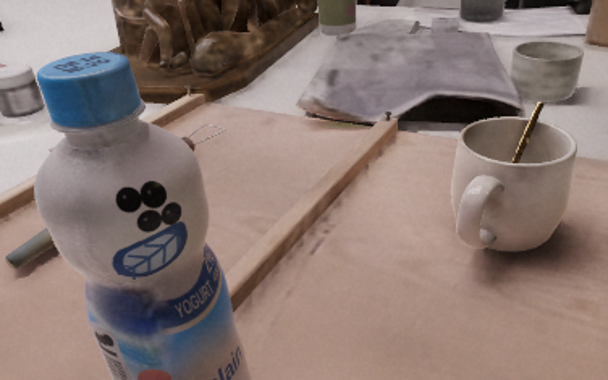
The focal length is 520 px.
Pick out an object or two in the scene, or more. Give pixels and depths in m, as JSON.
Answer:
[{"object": "plastic bottle", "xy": [149, 270], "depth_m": 0.200}]

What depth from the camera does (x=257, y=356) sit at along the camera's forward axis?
330 millimetres

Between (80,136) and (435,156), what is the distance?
1.366ft

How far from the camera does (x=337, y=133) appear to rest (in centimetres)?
61.2

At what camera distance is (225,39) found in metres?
0.769

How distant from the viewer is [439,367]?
307 millimetres

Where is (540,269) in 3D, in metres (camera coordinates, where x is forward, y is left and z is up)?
(0.375, -0.178, -0.060)

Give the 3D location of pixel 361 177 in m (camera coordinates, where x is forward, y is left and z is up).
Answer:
(0.519, -0.058, 0.011)

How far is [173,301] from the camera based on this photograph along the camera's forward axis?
21.4 centimetres

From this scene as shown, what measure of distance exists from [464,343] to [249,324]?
0.474 ft

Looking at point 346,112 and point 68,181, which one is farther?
point 346,112

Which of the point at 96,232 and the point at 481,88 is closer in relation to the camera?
the point at 96,232

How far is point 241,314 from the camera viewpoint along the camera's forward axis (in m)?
0.365

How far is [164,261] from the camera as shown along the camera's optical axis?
0.200 m

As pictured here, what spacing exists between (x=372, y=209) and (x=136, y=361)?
0.285 meters

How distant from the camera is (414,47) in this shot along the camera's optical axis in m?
0.843

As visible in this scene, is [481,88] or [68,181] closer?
[68,181]

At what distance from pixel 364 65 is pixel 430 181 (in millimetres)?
345
